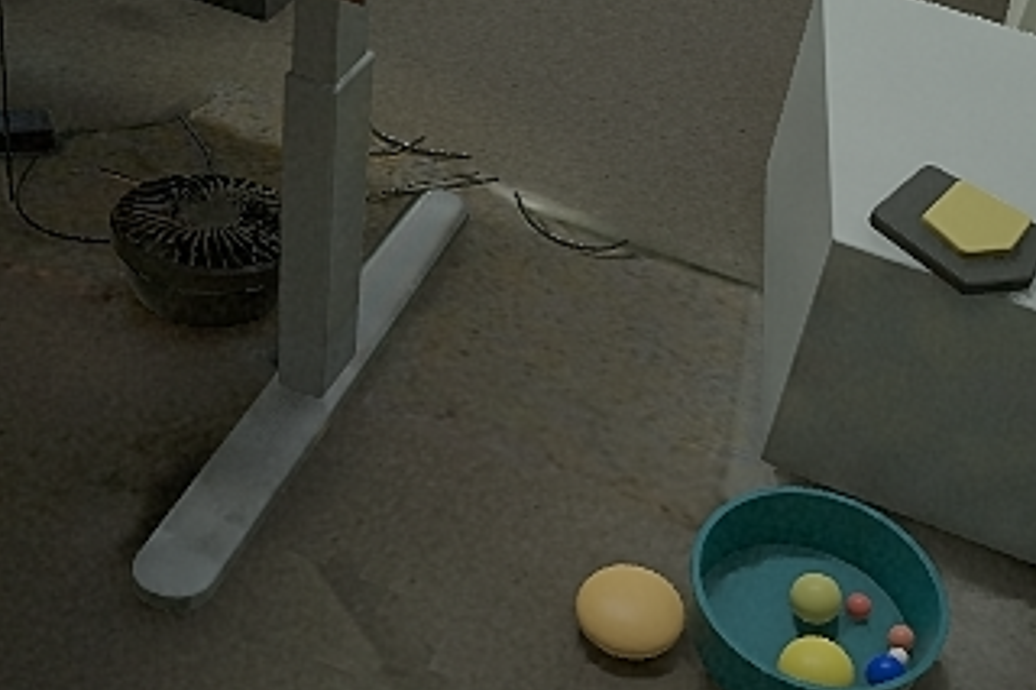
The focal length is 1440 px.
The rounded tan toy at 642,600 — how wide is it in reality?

0.10 metres

